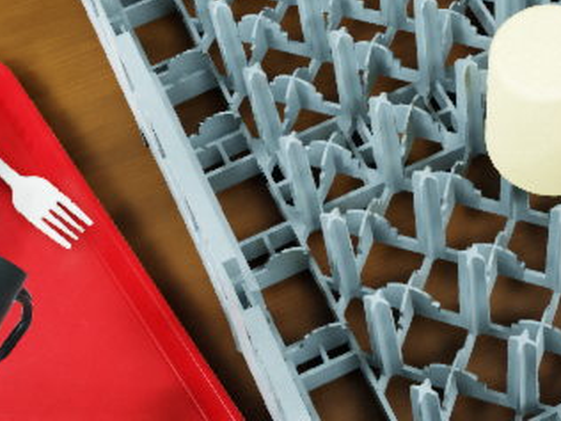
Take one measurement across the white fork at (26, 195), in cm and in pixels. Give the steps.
True span ~ 2.3 cm
Edge pixels: (16, 208), (41, 177)
Span in pixels = sqrt((41 - 16)**2 + (208 - 177)**2) = 40 px
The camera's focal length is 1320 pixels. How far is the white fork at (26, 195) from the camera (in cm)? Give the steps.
Distance from the camera = focal length * true span / span in pixels = 1320 * 2.3 / 40 = 75.9 cm
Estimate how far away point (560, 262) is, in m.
0.691
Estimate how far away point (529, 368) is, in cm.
64.6
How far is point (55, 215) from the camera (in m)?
0.787
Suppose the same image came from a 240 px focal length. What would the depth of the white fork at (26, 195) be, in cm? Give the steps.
Distance from the camera = focal length * true span / span in pixels = 240 * 2.3 / 40 = 13.8 cm
